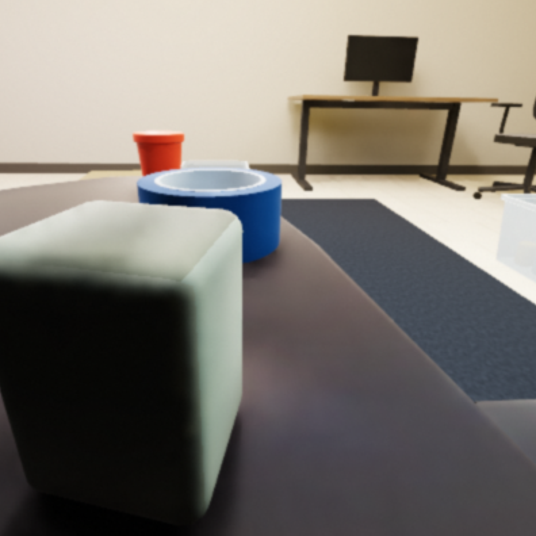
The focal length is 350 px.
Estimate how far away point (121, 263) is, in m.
0.06
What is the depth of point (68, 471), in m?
0.08
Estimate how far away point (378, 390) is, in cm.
12.9
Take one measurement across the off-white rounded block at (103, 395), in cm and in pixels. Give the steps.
Physical size ≈ 7.5 cm
Opposite edges: (103, 200), (103, 507)
Size in the image = 507 - 200 = 307 px
